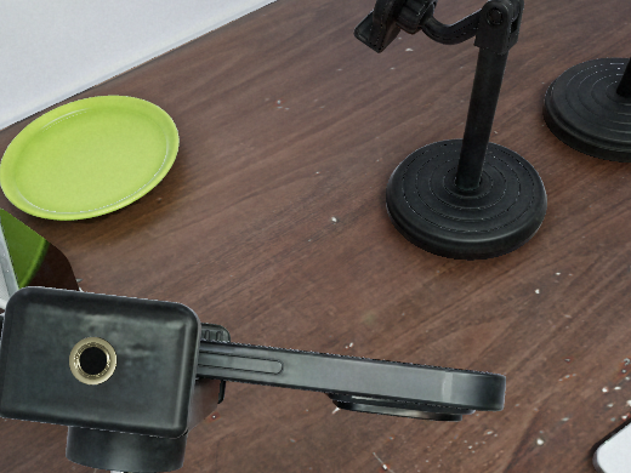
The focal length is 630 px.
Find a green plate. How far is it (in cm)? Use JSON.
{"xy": [100, 144], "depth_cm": 54.6}
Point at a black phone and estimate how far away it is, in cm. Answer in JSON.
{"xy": [283, 369], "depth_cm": 12.1}
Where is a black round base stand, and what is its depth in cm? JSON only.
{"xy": [617, 102], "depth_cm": 48.3}
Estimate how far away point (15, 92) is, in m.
0.61
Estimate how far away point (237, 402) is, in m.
0.40
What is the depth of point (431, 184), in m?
0.46
